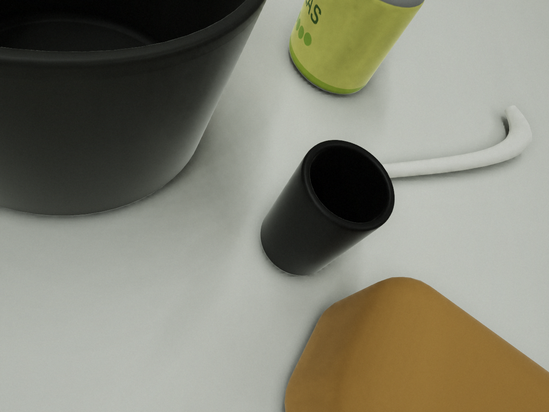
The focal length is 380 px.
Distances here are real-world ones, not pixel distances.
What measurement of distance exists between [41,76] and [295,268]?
88 mm

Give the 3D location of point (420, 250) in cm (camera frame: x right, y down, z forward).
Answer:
(6.0, 1.8, 15.6)

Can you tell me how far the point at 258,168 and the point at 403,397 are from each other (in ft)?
0.309

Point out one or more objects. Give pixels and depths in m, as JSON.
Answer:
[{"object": "white curved rod", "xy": [516, 128], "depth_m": 0.205}, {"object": "black beaker", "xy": [329, 225], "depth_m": 0.099}]

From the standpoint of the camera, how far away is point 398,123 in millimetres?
187

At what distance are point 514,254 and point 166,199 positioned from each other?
156mm

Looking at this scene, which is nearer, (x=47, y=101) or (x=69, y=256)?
(x=47, y=101)

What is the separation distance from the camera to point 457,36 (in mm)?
248

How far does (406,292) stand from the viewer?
0.291ft

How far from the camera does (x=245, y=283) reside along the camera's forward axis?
0.124 metres

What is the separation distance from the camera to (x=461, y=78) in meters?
0.226

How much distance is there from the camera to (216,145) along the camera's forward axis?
0.144m

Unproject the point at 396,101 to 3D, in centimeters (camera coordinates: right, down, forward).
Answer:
(6.3, -5.4, 19.5)

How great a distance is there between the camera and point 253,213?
13.7 centimetres

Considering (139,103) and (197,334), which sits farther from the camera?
(197,334)

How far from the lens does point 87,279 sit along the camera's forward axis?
4.27 inches

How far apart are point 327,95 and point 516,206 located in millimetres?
110

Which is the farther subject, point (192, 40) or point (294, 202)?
point (294, 202)
